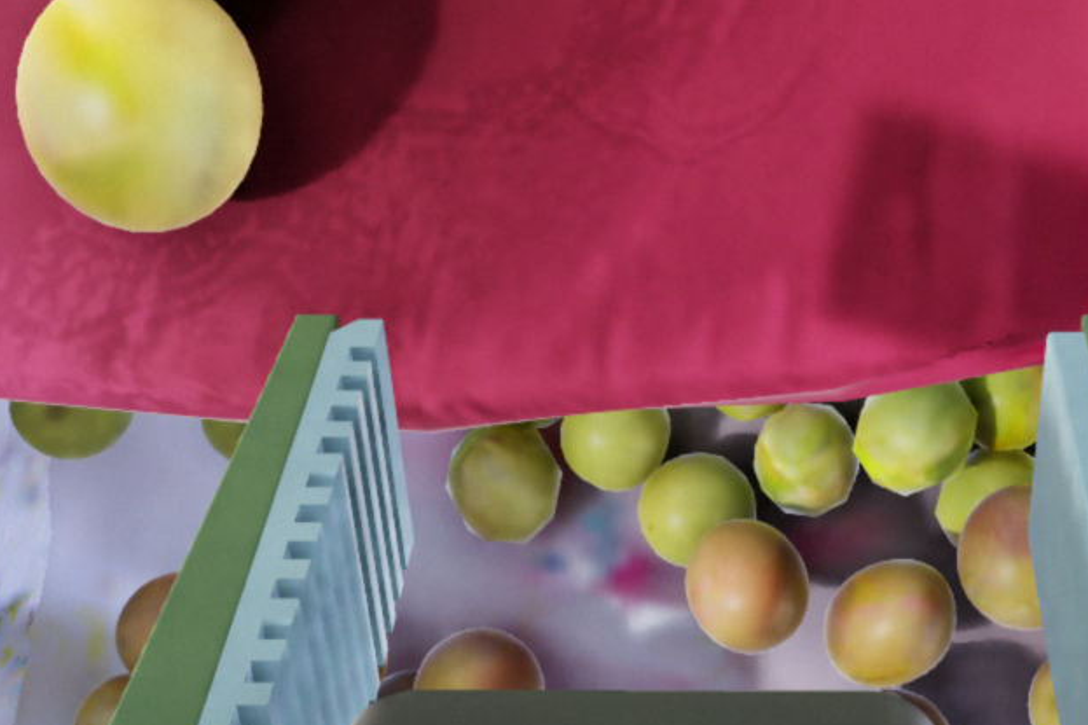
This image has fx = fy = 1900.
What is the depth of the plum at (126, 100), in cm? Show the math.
Actual size ~ 2.8 cm
Opposite edges: (17, 100), (261, 100)
Size in the image = 261 - 17 = 244 px
Depth = focal length * actual size / size in the image = 1900 * 2.8 / 244 = 21.8 cm
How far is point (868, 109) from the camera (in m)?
0.208
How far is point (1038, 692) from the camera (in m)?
0.519
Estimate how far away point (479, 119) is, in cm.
23.8
